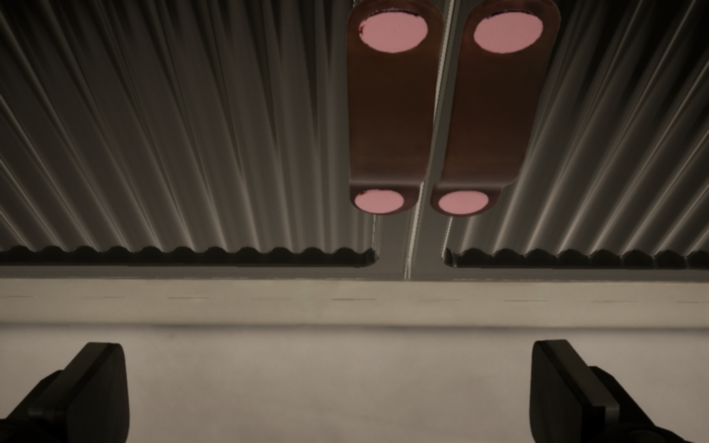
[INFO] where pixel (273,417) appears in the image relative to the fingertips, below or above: below
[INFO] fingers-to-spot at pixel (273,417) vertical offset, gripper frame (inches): 2.9 down
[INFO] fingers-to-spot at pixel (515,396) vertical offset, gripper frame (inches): 2.7 down
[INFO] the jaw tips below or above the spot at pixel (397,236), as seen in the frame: below
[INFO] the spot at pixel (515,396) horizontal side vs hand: right
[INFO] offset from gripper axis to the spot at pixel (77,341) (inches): 4.3 to the left, then 2.0 down
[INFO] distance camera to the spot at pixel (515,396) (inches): 13.0
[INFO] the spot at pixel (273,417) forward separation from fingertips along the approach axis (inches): 4.9
